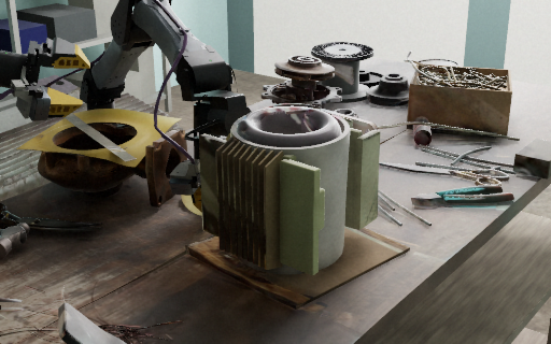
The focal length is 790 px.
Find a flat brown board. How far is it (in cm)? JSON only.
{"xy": [283, 288], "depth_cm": 116.9}
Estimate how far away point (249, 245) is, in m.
1.181
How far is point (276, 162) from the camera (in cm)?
112.3
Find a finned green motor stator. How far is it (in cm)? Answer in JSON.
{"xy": [274, 196], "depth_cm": 114.1}
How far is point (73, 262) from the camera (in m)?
1.257
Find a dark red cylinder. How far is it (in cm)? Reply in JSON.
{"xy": [423, 131], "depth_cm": 173.0}
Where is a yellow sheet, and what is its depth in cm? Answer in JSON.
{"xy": [144, 133], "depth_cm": 149.0}
